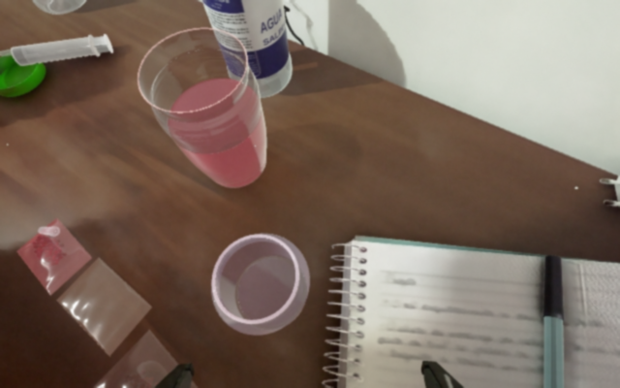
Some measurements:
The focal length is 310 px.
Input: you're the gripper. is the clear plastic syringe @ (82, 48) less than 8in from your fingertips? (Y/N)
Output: N
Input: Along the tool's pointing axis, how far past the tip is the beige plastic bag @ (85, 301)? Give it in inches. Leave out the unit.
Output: 4.2
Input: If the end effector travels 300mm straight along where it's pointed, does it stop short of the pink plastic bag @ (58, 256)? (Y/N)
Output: N
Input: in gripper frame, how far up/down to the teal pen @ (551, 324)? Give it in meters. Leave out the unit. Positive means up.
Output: -0.051
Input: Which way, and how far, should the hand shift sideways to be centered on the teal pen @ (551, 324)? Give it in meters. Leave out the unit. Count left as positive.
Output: -0.151
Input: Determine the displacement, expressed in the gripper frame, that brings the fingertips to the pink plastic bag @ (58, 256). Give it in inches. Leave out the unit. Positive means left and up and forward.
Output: (8.1, -2.1, 5.2)
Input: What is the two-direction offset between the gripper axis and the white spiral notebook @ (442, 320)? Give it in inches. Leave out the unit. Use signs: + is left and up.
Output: (-3.5, -2.3)
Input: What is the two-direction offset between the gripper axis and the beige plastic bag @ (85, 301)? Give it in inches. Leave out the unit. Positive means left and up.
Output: (6.9, -3.0)
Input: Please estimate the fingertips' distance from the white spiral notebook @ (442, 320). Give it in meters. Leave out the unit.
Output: 0.129
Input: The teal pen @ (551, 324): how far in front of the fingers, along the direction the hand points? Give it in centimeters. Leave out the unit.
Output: 6.4
